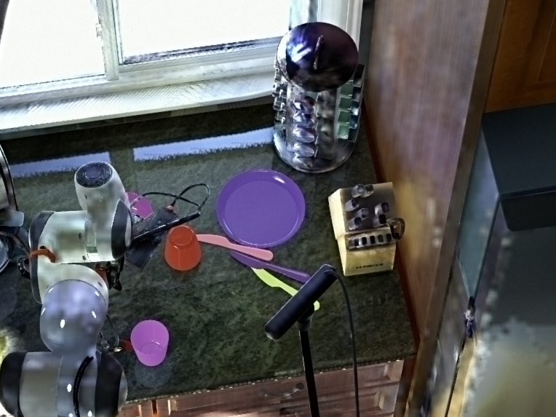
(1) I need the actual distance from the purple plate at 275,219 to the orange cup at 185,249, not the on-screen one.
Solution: 0.23 m
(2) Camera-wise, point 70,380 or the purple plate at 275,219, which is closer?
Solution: point 70,380
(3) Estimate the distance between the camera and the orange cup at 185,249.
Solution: 4.06 m
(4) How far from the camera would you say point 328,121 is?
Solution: 4.09 m
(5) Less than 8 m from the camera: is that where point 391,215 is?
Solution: yes
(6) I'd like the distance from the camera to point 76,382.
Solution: 3.31 m
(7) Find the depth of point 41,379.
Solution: 3.32 m
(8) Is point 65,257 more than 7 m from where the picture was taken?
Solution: no
